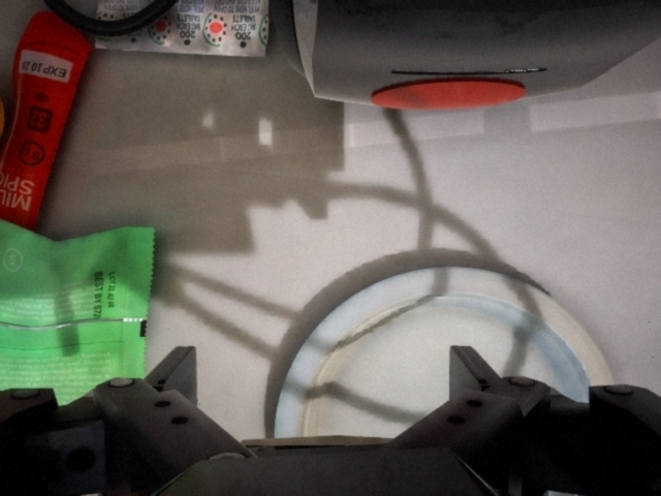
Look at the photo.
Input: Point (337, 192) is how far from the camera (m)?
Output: Approximately 0.282 metres.
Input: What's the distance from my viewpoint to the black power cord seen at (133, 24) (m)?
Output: That's 0.260 metres.
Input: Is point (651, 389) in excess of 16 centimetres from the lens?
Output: Yes
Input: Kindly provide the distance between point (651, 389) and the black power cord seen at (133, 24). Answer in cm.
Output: Looks like 27.8 centimetres.
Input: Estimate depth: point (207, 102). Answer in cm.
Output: Somewhere near 27.9 centimetres.
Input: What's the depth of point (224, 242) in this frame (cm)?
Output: It's about 28.3 centimetres away.
